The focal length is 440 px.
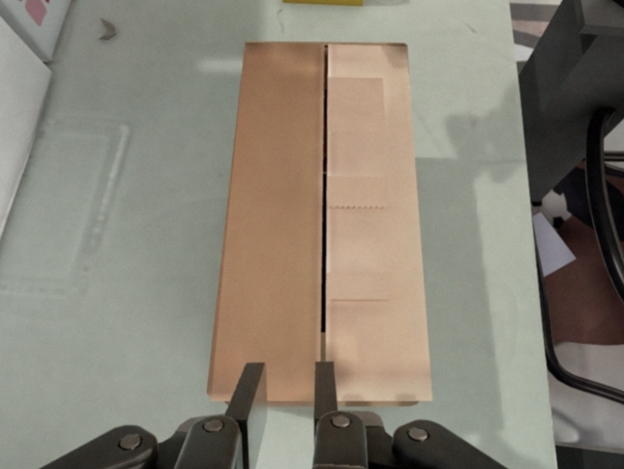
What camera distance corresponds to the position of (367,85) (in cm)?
27.4

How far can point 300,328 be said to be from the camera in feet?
0.720

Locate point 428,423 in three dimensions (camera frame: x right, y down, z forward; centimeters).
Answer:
(2.9, 4.6, 10.6)

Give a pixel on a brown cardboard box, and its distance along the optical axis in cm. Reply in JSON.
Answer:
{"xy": [286, 135], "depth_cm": 26.2}

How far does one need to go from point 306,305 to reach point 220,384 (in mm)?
55

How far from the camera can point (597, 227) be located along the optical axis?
58.6cm

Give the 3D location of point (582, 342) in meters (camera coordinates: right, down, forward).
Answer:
(0.528, 0.210, 0.829)

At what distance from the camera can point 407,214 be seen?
0.791 feet

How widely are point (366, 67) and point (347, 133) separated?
0.051m

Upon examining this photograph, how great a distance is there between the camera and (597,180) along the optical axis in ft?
1.979

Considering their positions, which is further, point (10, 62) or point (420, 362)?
point (10, 62)

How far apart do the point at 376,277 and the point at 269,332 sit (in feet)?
0.200

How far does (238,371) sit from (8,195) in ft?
1.008

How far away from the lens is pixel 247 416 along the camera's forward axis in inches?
4.68

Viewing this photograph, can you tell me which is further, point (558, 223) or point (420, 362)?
point (558, 223)

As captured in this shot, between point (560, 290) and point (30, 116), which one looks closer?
point (30, 116)

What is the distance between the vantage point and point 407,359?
0.696 ft

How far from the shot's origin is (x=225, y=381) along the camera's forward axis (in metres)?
0.211
